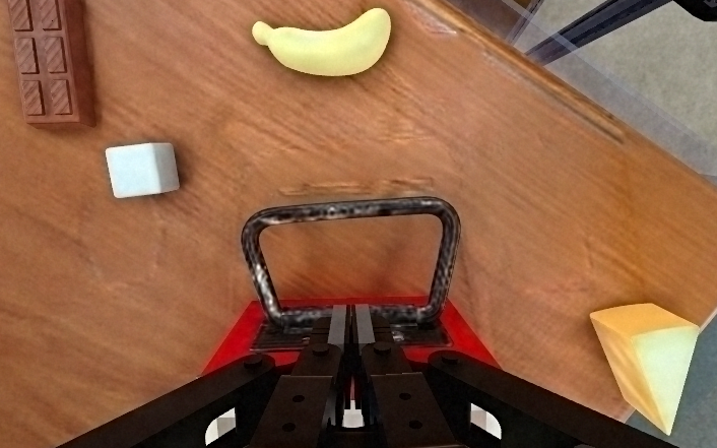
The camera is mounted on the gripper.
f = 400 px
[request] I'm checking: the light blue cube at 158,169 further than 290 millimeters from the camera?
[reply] no
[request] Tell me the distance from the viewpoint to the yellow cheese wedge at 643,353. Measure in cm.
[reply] 20.0 centimeters
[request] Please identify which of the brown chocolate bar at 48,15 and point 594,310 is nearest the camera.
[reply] the brown chocolate bar at 48,15
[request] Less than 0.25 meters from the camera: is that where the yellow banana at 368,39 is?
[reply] yes
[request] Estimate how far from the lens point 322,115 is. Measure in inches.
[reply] 8.4 inches
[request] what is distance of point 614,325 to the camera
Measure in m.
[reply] 0.212 meters
